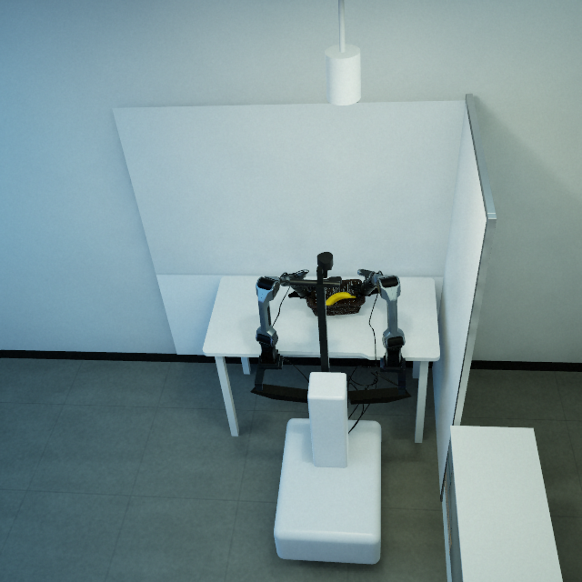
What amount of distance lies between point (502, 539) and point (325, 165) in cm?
187.2

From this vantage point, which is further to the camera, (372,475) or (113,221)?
(113,221)

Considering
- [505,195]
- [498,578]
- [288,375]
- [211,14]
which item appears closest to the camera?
[498,578]

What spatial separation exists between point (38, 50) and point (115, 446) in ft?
7.209

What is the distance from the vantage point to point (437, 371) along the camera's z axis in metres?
4.044

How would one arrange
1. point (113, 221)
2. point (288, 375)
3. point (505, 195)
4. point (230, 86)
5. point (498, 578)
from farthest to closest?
point (288, 375) > point (113, 221) > point (505, 195) > point (230, 86) > point (498, 578)

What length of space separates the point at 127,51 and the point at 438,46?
1395 mm

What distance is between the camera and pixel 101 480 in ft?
12.981

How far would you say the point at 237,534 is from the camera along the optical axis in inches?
143.72

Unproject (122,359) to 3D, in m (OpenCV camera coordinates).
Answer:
(-1.104, 0.449, 4.627)

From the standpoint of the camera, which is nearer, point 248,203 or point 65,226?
point 248,203

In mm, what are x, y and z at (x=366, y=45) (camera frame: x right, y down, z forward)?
(329, -1074, 3097)

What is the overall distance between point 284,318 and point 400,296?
0.638 metres

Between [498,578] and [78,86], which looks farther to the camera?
[78,86]

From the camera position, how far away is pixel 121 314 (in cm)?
438.6

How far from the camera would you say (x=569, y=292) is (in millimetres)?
3915

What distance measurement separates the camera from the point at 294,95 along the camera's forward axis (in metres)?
3.286

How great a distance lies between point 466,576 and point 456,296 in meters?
1.234

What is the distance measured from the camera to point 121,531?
371.2 cm

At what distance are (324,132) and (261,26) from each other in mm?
566

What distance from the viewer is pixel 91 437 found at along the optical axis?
4184 mm

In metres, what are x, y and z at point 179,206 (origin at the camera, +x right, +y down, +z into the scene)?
(-0.591, -0.446, 3.752)

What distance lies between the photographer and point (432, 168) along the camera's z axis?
3445mm
